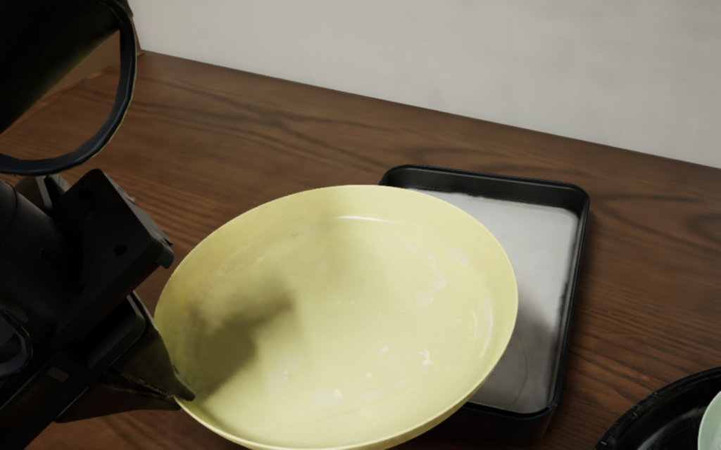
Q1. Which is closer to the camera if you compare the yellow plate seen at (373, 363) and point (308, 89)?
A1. The yellow plate seen at (373, 363)

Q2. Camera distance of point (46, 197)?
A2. 29.3 cm

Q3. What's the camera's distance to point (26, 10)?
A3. 19.8 cm

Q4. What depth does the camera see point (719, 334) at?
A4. 53.5 cm

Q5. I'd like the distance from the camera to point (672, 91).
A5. 69.8 cm

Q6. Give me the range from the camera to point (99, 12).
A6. 21.3 cm

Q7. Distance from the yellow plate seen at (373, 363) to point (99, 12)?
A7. 20.7 cm

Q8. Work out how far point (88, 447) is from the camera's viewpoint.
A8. 49.0 cm

